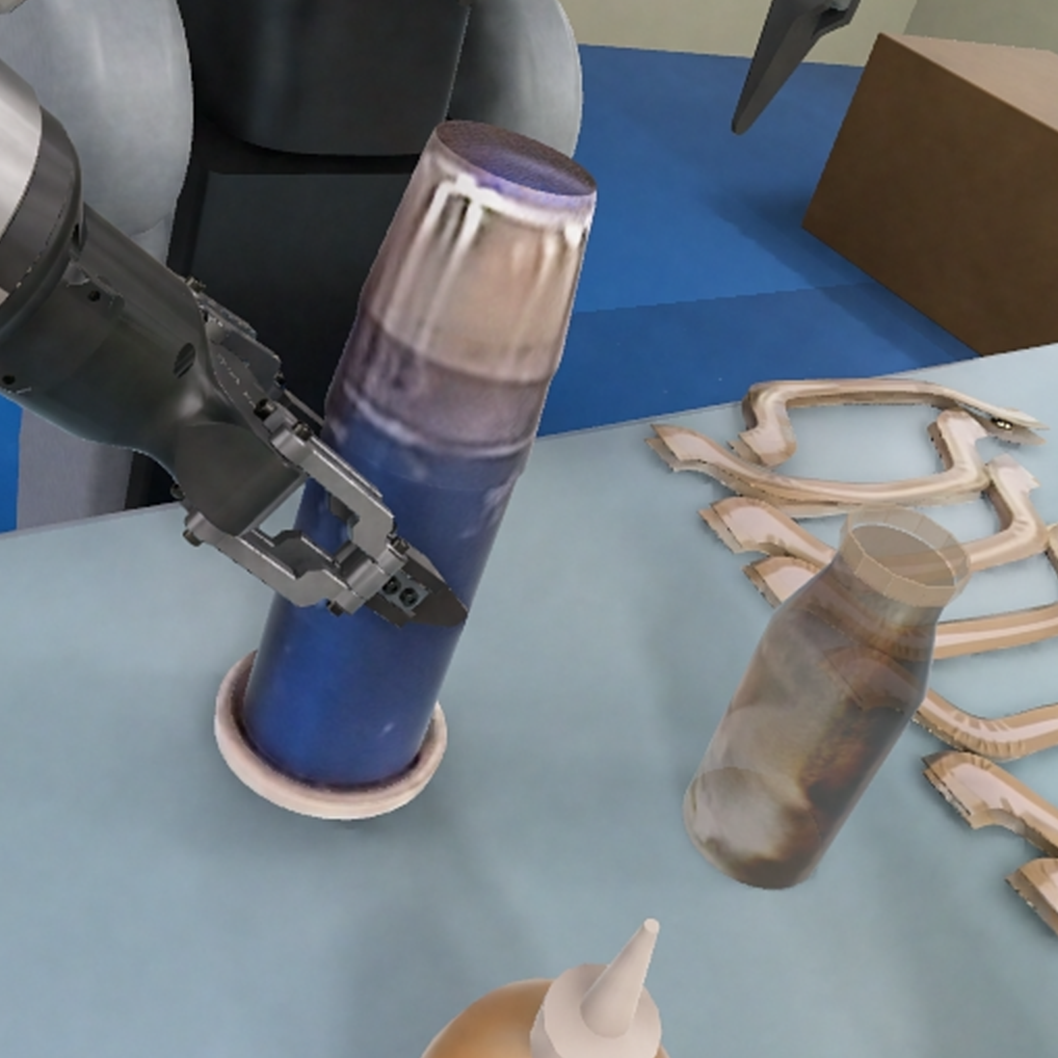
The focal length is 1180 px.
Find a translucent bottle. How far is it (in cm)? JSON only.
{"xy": [857, 705], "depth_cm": 41.6}
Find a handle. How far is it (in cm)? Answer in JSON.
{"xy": [1015, 508], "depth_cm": 77.2}
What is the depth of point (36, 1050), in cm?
35.3
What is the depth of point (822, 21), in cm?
28.7
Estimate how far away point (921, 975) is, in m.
0.468
